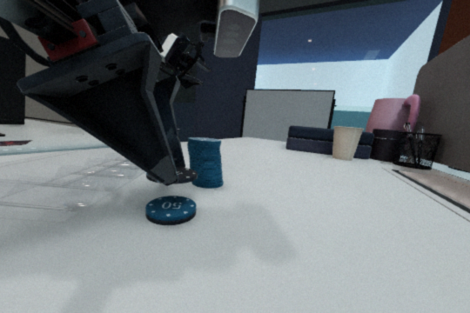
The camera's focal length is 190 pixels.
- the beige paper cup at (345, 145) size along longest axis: 9.5 centimeters
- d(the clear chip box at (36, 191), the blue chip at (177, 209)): 8.8 centimeters
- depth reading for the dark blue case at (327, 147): 62.8 centimeters
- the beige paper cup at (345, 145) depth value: 53.1 centimeters
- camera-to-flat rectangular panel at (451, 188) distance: 32.0 centimeters
